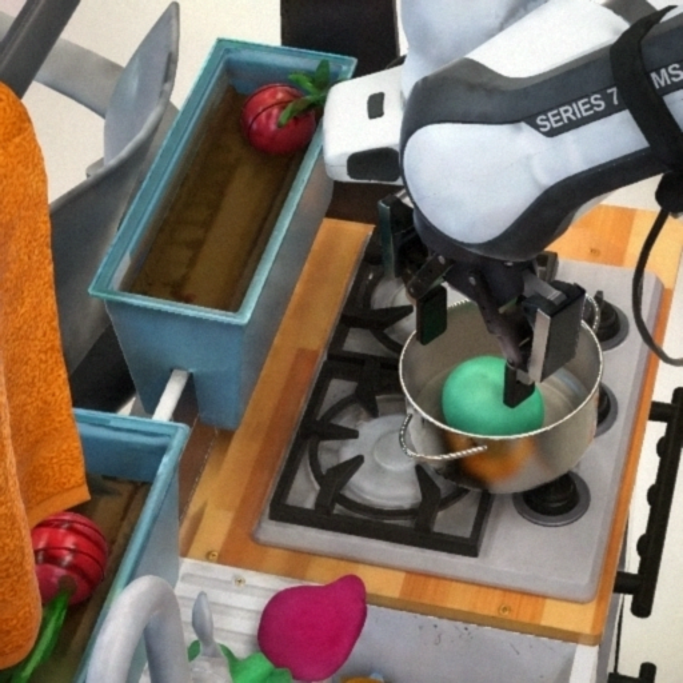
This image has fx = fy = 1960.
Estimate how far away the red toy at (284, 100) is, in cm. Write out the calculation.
Real size ≈ 4.2 cm
Edge pixels: (263, 86), (315, 120)
Size in pixels = sqrt((315 - 263)^2 + (120 - 86)^2) = 62 px
Depth = focal length * real size / size in pixels = 1960 * 4.2 / 62 = 132.8 cm
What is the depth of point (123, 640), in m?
0.950
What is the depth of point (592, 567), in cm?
122.4
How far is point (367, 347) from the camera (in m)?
1.367
